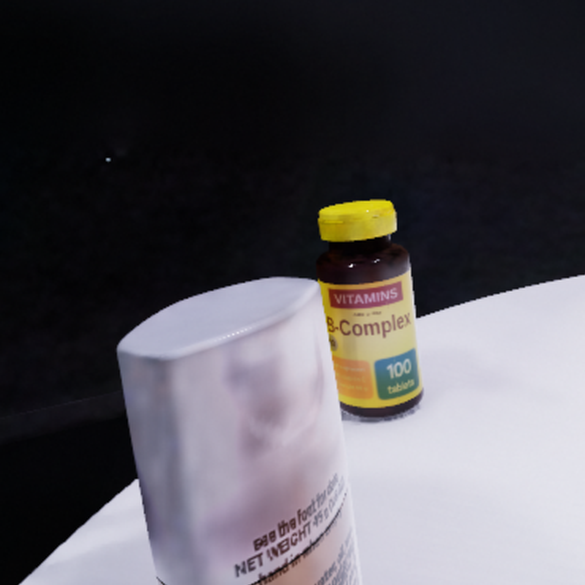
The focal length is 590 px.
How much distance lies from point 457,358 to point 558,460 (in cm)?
12.0

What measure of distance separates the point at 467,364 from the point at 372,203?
0.126 metres

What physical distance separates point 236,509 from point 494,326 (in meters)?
0.348

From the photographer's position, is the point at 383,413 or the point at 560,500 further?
the point at 383,413

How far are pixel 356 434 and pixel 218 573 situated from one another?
0.204m

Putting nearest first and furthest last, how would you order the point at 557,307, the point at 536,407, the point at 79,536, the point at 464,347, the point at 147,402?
the point at 147,402 < the point at 79,536 < the point at 536,407 < the point at 464,347 < the point at 557,307

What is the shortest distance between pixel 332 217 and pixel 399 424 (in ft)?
0.360

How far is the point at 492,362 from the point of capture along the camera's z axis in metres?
0.364

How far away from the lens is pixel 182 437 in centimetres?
10.1

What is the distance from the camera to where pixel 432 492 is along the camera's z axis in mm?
253

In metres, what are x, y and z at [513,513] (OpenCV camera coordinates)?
(0.083, 0.081, 0.235)

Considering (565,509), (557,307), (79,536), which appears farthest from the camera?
(557,307)

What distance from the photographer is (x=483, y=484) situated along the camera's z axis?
0.254 m

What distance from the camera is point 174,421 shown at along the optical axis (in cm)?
10.1

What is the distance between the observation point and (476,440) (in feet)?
0.937

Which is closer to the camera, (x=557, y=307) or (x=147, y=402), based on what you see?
(x=147, y=402)

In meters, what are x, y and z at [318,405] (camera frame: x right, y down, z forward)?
(0.005, 0.022, 0.119)

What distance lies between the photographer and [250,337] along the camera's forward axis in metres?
0.104

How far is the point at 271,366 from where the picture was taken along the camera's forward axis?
107 millimetres

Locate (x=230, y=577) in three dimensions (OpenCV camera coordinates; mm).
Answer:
(-11, 49, 109)

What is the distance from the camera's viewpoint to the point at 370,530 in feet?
0.776

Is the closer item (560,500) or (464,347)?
(560,500)

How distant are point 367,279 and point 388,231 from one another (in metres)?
0.027
